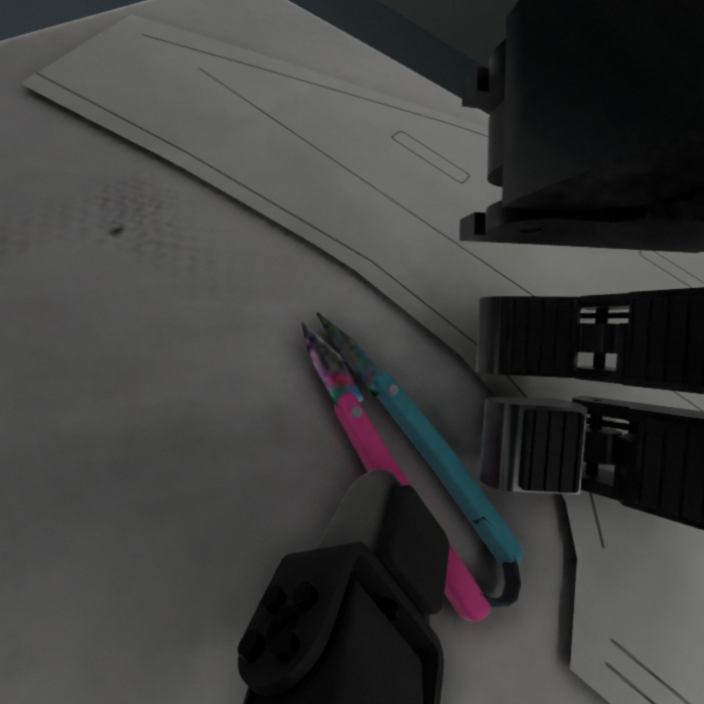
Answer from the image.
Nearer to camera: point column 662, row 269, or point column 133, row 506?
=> Point column 133, row 506
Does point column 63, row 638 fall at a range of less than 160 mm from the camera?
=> Yes
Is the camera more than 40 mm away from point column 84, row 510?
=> Yes
